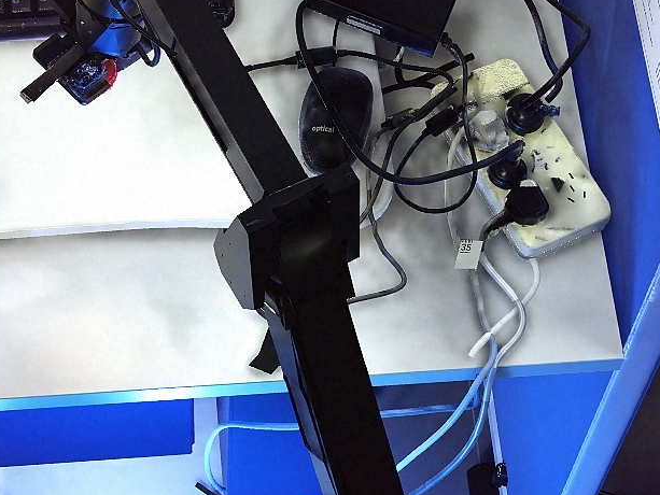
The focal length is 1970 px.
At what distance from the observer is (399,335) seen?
1705mm

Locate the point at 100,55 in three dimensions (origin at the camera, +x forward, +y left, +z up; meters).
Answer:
(1.486, 0.173, 0.145)

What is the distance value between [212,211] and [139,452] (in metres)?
0.729

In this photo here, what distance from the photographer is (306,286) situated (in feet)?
4.415

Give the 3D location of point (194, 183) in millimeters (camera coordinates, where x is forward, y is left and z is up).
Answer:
(1700, 117, 55)

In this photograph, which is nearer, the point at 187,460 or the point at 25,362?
the point at 25,362

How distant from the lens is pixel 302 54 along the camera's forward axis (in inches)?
67.82

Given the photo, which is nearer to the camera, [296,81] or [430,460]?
[296,81]

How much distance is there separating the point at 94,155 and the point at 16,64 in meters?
0.119

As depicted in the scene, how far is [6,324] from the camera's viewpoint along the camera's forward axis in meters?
1.690

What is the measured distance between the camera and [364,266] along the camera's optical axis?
1.736 meters

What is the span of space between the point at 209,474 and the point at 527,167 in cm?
58.8

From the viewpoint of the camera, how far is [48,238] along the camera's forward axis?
1.732 meters

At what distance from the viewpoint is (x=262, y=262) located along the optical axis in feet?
4.273

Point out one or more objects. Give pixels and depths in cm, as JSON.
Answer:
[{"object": "black plug", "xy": [523, 209], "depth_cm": 171.4}]

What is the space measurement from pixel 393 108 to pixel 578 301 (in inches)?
9.98

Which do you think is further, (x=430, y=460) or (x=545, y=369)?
(x=430, y=460)

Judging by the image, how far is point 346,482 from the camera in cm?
142.7
